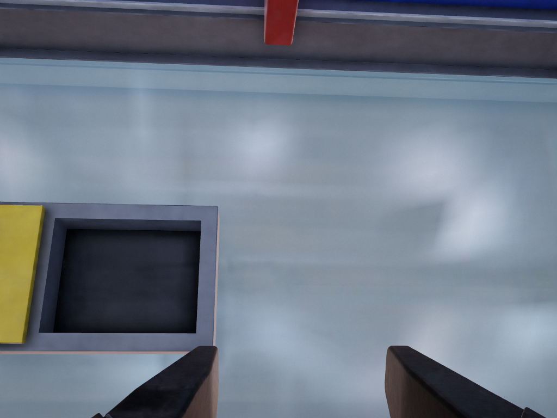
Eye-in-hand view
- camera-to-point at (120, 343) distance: 14.7 centimetres.
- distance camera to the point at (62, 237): 16.4 centimetres.
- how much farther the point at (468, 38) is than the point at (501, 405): 11.1 centimetres.
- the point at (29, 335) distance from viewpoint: 14.6 centimetres.
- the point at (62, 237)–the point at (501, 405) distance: 13.6 centimetres.
